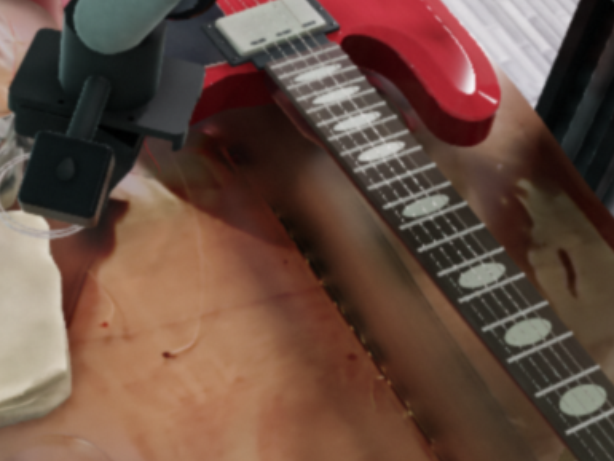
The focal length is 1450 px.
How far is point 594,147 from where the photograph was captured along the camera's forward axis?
44.40 inches

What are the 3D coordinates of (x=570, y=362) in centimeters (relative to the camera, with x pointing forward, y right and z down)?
(83.9, 15.2, 7.6)

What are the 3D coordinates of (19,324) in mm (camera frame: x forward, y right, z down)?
(887, -177, 58)

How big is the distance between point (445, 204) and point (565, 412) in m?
0.16

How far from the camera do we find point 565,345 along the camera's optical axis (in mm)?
847

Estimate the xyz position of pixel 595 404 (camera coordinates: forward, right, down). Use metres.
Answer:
(0.820, 0.163, 0.098)

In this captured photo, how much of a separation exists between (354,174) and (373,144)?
0.03m

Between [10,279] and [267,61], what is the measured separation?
229mm

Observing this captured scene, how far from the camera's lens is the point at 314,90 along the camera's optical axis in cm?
96.0

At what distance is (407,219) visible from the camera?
89.6cm

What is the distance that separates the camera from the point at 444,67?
1.00 meters

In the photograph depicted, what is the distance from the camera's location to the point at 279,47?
992 millimetres

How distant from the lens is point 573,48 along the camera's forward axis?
1084 mm

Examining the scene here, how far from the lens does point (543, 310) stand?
862mm

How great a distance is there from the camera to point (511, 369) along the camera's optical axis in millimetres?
833
